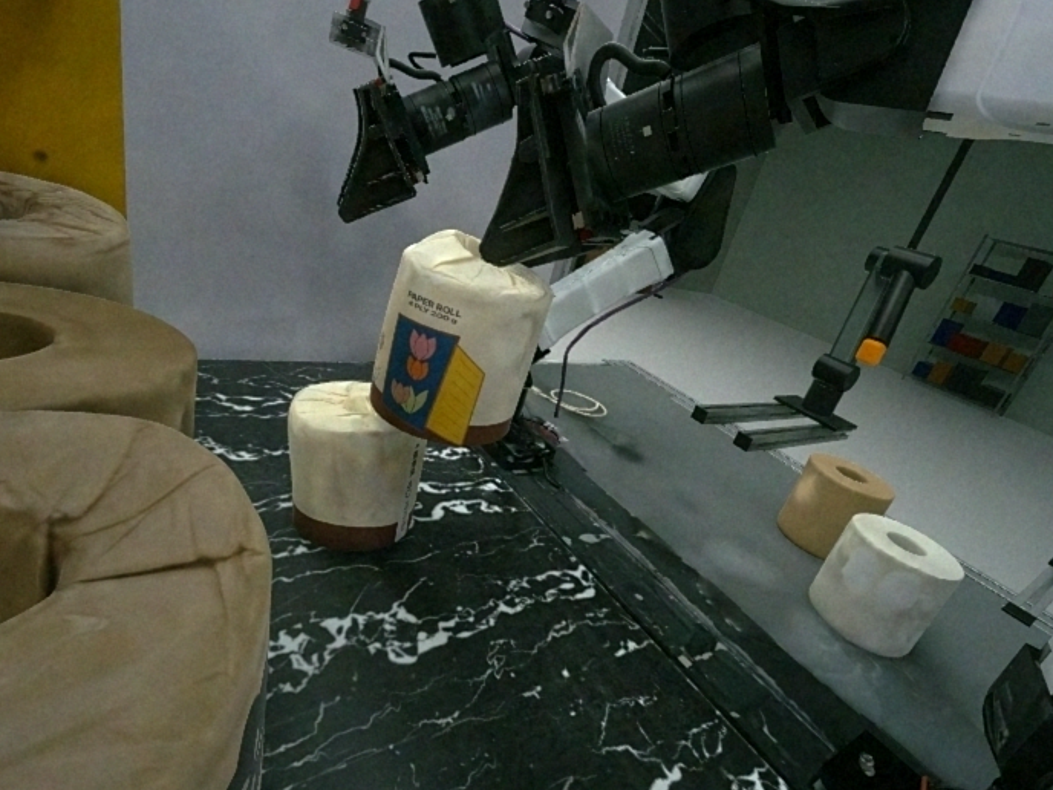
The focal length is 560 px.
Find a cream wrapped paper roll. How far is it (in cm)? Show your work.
Position in the image: (475, 340)
Opposite edges: (423, 439), (483, 260)
Size in pixels = sqrt((483 - 423)**2 + (439 - 260)**2) = 189 px
Physical size ~ 12.7 cm
Depth = focal length * physical size / size in pixels = 560 * 12.7 / 189 = 37.6 cm
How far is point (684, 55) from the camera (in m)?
0.33
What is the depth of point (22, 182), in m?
0.25
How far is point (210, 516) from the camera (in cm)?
10.7
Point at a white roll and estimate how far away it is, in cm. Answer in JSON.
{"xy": [882, 597], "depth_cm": 53.8}
